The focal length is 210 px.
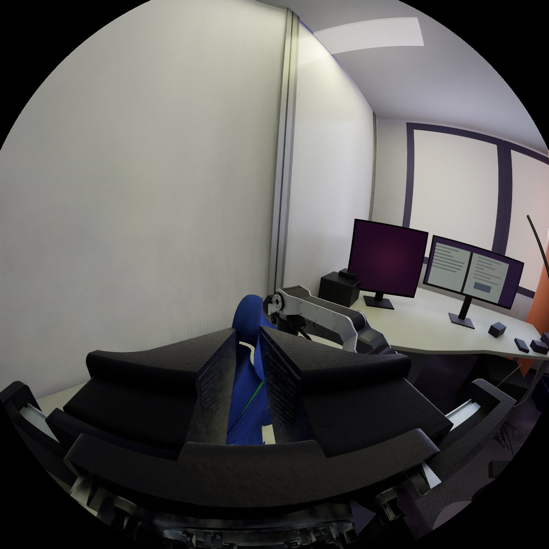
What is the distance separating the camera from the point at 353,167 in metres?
1.51

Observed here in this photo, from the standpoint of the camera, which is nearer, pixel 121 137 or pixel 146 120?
pixel 121 137

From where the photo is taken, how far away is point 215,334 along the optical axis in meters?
0.08

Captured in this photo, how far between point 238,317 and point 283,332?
0.085ft

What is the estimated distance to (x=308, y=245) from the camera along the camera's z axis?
1.22 metres

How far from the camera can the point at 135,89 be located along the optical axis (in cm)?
38.5

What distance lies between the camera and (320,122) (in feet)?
3.29

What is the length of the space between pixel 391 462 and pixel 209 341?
6.5 centimetres

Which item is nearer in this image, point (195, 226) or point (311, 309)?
point (311, 309)

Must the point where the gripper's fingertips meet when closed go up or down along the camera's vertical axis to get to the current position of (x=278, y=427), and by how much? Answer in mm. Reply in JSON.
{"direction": "down", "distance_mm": 19}

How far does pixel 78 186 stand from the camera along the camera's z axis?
15.12 inches

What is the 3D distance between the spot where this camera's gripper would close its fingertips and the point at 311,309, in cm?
28.4

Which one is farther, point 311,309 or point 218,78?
point 218,78

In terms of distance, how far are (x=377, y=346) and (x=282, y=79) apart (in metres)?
1.12

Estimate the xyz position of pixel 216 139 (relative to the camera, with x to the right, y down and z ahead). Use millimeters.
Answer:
(-235, -548, 695)

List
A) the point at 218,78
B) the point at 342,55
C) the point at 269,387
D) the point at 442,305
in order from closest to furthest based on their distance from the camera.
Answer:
the point at 269,387 < the point at 218,78 < the point at 342,55 < the point at 442,305

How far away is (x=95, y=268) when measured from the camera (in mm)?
499

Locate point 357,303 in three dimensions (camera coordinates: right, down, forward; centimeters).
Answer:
(59.2, 20.9, 138.4)

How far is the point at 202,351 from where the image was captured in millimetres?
53

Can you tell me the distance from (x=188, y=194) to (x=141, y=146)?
26.4 centimetres

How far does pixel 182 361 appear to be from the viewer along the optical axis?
0.139 feet

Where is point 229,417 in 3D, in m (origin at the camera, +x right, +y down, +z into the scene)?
(-0.036, 0.115, 0.136)

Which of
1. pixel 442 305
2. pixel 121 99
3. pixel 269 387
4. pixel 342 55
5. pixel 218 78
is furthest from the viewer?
pixel 442 305

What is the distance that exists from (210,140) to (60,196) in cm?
59.0

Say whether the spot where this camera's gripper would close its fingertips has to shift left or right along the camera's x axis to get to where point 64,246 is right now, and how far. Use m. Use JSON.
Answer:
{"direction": "left", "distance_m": 0.626}

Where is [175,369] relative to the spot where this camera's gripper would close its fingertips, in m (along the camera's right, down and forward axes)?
(-0.006, -0.014, -0.077)

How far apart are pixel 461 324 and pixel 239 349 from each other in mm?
1697
